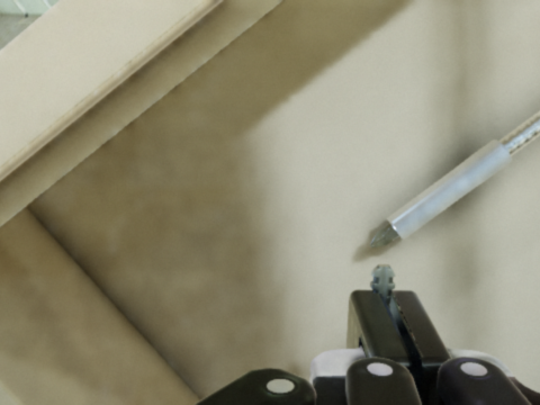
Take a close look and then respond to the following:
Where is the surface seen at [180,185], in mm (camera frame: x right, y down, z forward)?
(-34, -7, 265)

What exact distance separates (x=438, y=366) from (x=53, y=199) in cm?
17.9

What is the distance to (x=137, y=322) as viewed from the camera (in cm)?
27.8

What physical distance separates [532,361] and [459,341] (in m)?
0.033

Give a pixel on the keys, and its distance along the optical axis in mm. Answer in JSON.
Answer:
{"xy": [380, 281], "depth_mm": 162}

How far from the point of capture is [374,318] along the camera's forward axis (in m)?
0.149

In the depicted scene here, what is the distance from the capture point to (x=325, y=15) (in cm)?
25.2

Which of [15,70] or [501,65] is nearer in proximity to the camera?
[15,70]

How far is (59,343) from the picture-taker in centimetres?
22.1

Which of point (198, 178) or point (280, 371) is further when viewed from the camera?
point (198, 178)

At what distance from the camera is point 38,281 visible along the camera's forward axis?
23.6 centimetres

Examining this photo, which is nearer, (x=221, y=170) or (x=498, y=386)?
(x=498, y=386)

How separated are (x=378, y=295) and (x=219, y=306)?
4.99 inches

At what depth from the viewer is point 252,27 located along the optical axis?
25.2 centimetres

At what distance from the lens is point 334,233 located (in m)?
0.272

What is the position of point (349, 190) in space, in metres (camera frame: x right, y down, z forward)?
(0.031, -0.005, 0.268)

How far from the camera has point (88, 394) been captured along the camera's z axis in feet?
0.710

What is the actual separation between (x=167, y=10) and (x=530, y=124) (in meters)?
0.155
